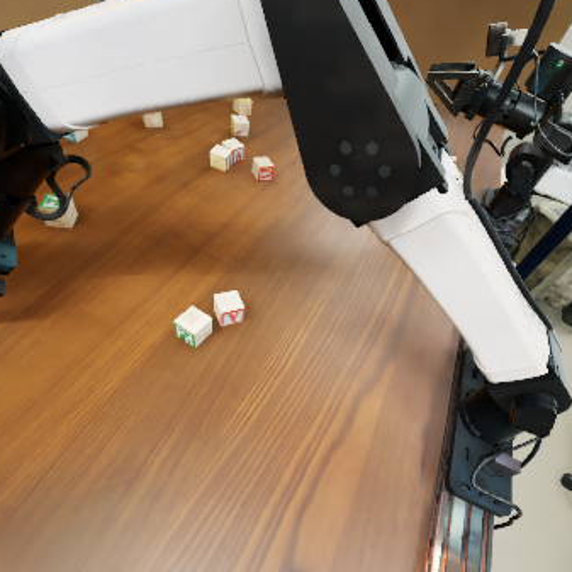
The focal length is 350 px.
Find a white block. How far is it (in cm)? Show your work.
Position in the image: (190, 333)
Edge pixels: (183, 340), (202, 312)
Span in the image = sqrt((202 - 183)^2 + (340 - 312)^2) = 34 px
Actual span ≈ 3.9 cm
Depth = focal length * actual span / span in the image = 350 * 3.9 / 34 = 40.1 cm
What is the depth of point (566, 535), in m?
1.166
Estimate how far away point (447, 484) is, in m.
0.366
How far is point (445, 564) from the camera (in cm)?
33.3
